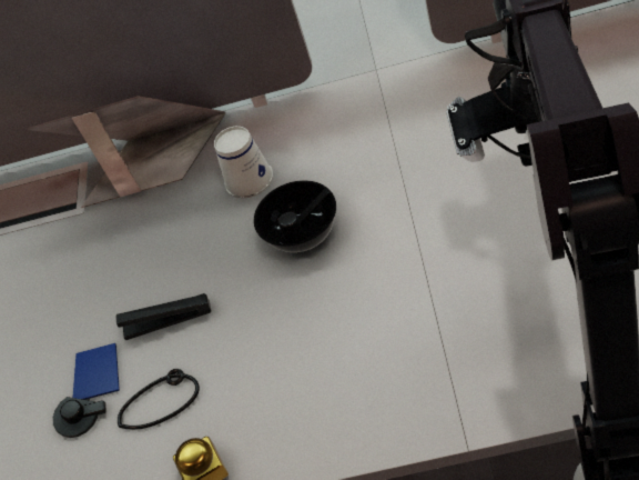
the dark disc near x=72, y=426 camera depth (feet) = 4
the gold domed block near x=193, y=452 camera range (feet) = 4
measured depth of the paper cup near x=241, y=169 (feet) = 5
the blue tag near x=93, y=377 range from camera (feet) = 4
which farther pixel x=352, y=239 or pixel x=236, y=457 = pixel x=352, y=239
